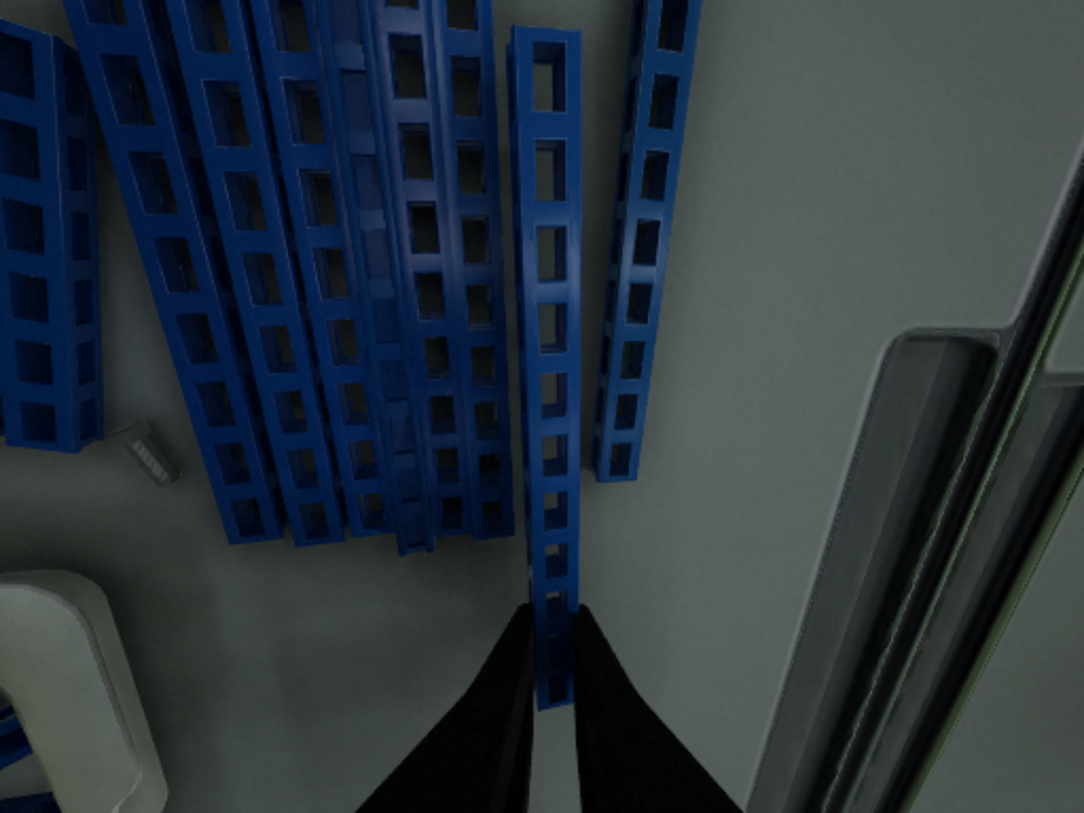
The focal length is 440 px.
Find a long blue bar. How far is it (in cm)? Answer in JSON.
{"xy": [566, 58], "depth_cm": 6.1}
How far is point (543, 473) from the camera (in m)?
0.081
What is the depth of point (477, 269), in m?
0.080
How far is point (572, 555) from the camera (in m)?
0.088
